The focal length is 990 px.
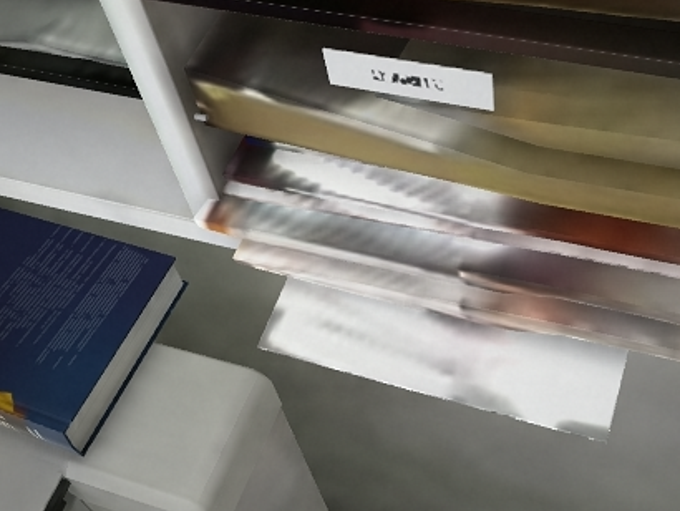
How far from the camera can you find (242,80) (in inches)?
14.46

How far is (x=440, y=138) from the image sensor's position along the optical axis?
13.91 inches

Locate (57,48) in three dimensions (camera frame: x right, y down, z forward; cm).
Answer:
(-11.7, -8.6, 40.9)

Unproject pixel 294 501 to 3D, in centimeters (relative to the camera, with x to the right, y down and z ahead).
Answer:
(-4.5, 24.6, 99.5)

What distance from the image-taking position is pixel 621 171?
339mm

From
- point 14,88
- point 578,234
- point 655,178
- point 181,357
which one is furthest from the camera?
point 181,357

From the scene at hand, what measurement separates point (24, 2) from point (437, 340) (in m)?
0.232

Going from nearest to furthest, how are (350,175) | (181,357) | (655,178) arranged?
1. (655,178)
2. (350,175)
3. (181,357)

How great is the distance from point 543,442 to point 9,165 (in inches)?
33.95

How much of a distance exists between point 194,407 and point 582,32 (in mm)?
630

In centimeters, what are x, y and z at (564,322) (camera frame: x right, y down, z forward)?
(8.3, 2.5, 36.2)

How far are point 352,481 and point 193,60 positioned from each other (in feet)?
4.089

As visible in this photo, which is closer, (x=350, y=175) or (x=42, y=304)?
(x=350, y=175)

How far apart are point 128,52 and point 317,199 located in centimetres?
9.7

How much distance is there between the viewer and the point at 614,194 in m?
0.338

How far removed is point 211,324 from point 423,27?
101.1 cm

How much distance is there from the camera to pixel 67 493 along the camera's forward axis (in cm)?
87.0

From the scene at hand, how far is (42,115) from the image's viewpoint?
1.637 feet

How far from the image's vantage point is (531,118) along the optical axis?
345 millimetres

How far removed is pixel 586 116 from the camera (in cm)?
34.0

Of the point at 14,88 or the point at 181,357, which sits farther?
the point at 181,357

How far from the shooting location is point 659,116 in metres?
0.334

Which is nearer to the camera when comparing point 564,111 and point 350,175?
point 564,111
